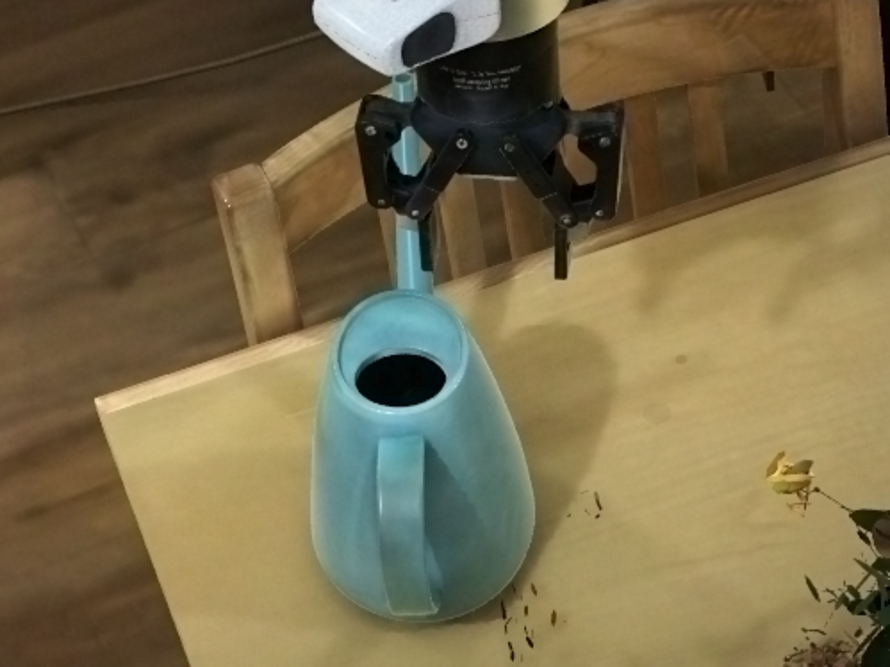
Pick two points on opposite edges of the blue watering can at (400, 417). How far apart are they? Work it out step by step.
Real span: about 11.6 cm
Opposite edges: (314, 417), (511, 417)
Span in the image = 511 - 314 = 197 px
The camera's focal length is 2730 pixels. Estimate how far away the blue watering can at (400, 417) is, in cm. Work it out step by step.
Depth = focal length * real span / span in the image = 2730 * 11.6 / 197 = 160.8 cm
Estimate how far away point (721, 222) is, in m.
1.827
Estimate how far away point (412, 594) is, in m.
1.536
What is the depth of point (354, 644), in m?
1.627
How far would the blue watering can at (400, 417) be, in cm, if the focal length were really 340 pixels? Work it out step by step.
Depth = focal length * real span / span in the image = 340 * 11.6 / 197 = 20.0 cm
